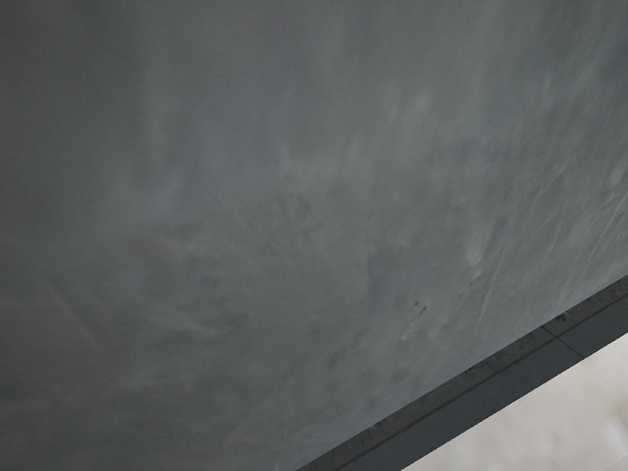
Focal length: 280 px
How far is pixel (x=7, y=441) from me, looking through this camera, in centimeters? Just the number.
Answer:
13.3
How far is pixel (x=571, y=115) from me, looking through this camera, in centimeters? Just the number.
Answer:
16.8
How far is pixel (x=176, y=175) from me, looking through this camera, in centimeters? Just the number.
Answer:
10.2
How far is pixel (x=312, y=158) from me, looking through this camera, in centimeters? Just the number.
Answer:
11.9
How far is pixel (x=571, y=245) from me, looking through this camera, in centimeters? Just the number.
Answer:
25.9
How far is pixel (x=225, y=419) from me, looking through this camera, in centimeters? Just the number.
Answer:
19.0
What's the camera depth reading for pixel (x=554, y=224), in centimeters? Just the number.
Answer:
22.7
